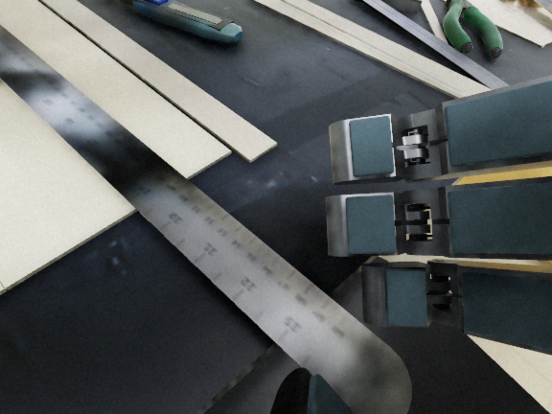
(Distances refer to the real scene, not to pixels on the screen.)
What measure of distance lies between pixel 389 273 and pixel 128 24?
0.31 metres

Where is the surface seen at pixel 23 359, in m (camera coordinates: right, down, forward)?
(-0.094, 0.057, 0.112)

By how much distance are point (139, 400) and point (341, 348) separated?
7.7cm

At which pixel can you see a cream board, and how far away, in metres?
(39, 172), 0.161 metres

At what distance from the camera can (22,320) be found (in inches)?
4.74

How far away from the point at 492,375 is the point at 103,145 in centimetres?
67.5

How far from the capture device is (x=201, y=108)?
0.20m

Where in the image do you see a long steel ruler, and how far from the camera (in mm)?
(363, 387), 105 mm

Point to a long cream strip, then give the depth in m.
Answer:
[456, 80], 0.248 m

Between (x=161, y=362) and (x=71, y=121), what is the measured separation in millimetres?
154

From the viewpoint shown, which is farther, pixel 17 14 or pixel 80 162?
pixel 17 14

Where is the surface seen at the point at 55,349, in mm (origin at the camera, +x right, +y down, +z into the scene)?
(-84, 55, 115)

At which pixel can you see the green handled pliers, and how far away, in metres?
[468, 11], 0.333 metres

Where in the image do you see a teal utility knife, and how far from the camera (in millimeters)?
(204, 18), 258 millimeters

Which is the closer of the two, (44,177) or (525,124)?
(525,124)

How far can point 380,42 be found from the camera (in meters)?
0.28

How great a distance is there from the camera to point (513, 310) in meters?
0.09

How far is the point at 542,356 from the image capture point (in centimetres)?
88.0

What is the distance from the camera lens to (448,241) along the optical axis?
10.0 cm

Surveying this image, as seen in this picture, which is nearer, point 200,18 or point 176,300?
point 176,300

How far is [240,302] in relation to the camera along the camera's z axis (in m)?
0.12

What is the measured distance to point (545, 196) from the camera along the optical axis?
82mm
